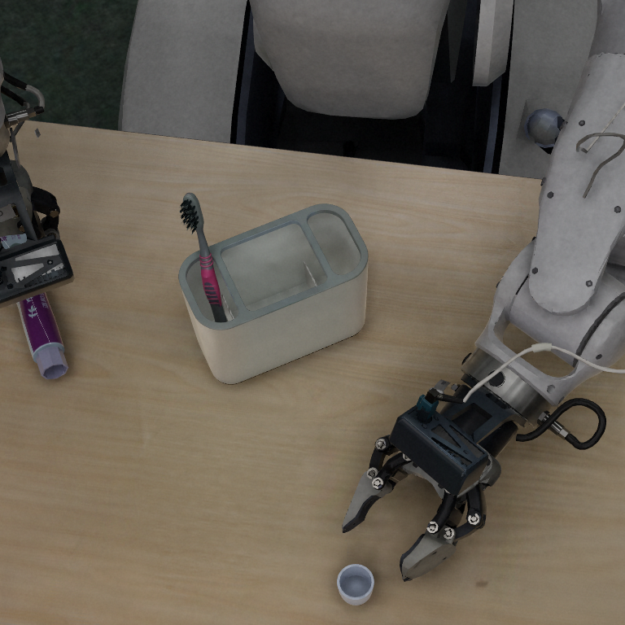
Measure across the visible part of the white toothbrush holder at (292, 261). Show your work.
True span ≈ 15.3 cm
Opposite edges: (193, 327), (368, 256)
Apparent span = sqrt((368 - 193)^2 + (327 - 256)^2) = 189 px
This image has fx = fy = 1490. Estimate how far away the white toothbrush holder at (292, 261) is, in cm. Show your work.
Depth = focal length * true span / apparent span = 1490 * 15.3 / 189 = 120.6 cm
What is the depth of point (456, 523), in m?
1.170
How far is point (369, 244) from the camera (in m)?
1.349
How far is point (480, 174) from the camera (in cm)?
138.0
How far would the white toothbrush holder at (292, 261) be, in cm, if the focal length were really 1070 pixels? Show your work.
Depth = focal length * true span / apparent span = 1070 * 15.3 / 189 = 86.6 cm
